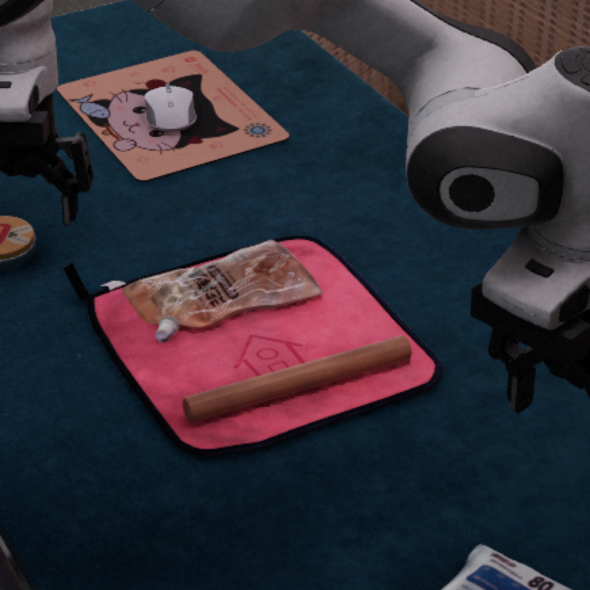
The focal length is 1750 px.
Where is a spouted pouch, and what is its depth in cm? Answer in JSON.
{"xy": [187, 303], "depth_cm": 179.4}
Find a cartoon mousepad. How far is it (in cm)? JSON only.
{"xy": [113, 99], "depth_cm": 220.0}
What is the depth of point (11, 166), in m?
1.85
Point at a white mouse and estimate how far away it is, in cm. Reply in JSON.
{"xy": [164, 110], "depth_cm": 212.4}
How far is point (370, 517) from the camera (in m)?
1.56
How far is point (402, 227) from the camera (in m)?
1.94
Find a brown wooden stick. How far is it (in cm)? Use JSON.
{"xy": [208, 404], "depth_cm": 165.8}
